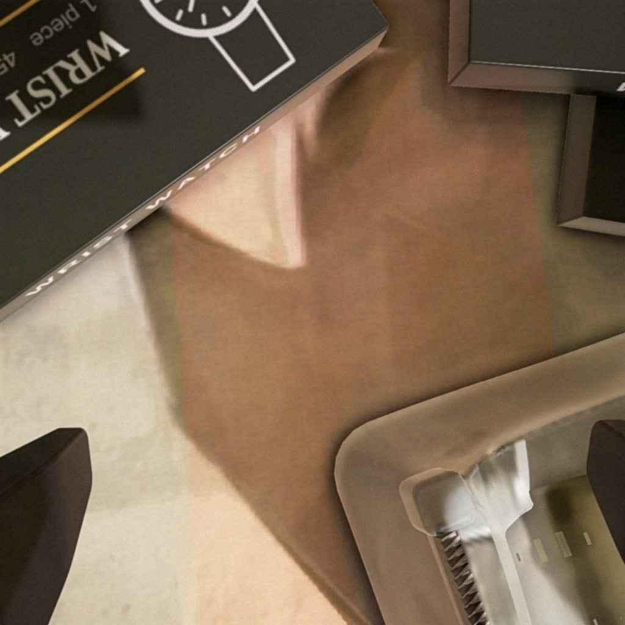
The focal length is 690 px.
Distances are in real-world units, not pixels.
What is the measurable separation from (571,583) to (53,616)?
0.523 feet

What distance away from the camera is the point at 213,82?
0.713 ft

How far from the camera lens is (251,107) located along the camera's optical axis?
21.9 centimetres

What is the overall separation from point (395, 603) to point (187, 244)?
0.13 m

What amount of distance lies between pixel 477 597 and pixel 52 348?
0.518 ft

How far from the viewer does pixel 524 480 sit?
6.95 inches

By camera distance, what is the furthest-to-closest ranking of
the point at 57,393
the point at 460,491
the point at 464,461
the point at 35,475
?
the point at 57,393 > the point at 464,461 > the point at 460,491 > the point at 35,475

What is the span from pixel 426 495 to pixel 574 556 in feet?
0.18

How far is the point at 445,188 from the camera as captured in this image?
0.25m

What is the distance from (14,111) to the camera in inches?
8.27

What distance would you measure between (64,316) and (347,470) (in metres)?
0.11

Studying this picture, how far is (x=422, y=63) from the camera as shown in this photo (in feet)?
0.83

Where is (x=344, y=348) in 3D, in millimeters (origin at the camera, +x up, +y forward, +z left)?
(-12, 240, -11)

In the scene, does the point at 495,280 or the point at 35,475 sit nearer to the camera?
the point at 35,475

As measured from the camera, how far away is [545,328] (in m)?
0.25

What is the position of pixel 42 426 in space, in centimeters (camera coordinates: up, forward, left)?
(-3.8, 23.0, 9.0)

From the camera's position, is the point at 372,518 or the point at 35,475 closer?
the point at 35,475

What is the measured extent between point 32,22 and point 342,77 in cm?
10.5

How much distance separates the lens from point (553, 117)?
9.96 inches

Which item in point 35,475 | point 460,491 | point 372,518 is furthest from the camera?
point 372,518

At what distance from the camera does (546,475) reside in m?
0.18

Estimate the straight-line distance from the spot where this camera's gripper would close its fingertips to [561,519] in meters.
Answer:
0.09

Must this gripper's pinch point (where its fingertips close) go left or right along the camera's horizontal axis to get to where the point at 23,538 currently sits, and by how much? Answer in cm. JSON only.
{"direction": "left", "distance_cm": 4.0}

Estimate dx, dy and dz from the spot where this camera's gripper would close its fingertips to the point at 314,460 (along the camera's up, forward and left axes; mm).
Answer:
(-28, 126, 4)

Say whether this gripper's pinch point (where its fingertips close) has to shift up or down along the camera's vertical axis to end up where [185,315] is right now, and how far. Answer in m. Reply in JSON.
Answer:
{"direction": "up", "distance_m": 0.022}

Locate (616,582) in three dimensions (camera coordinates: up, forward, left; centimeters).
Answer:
(-6.6, 16.9, -7.4)

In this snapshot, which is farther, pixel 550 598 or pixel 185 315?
pixel 185 315
